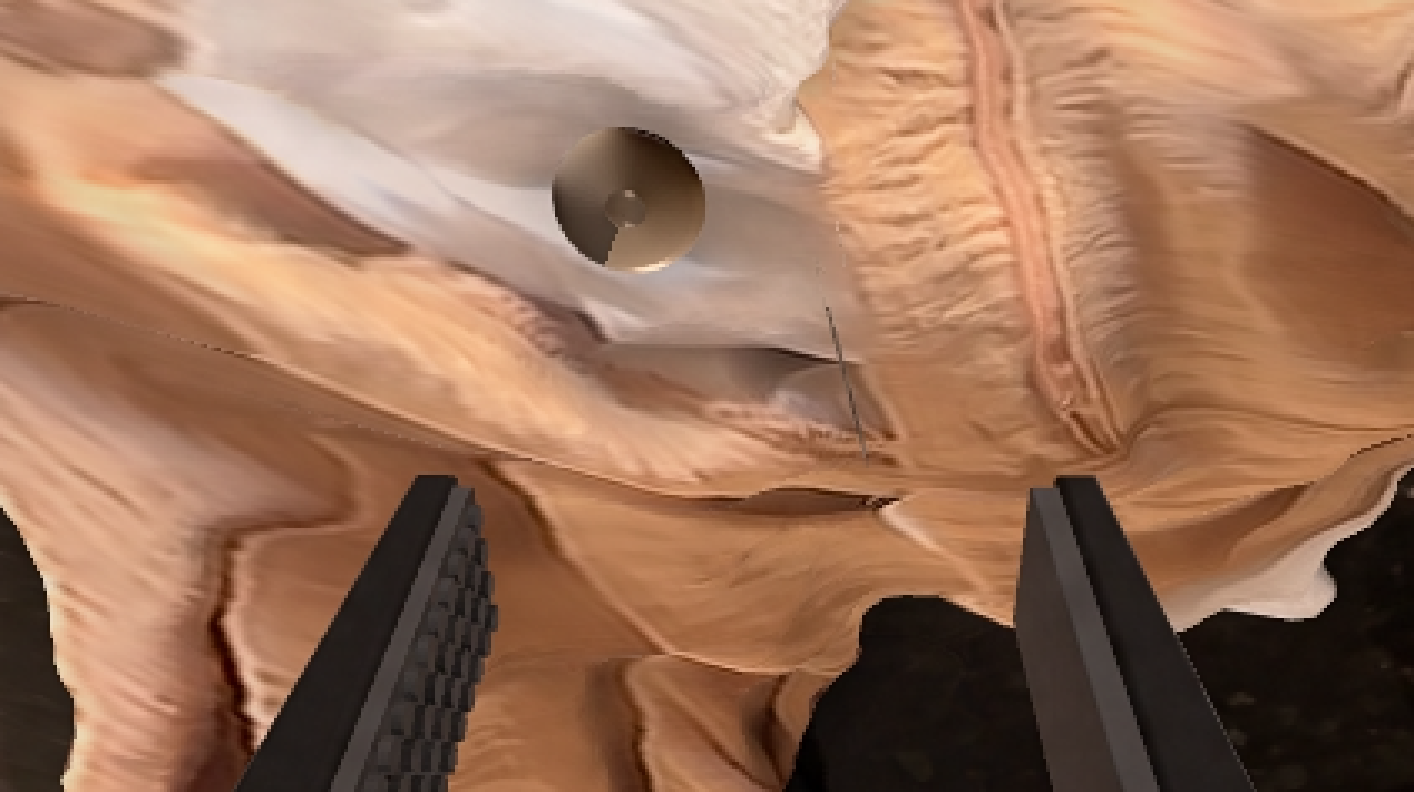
<question>From this photo, how wide is the round button in centimetres? No need to be exact. Number only.</question>
<answer>2</answer>
<question>What distance is the round button from the camera at in centimetres? No need to be exact. Number only.</question>
<answer>17</answer>
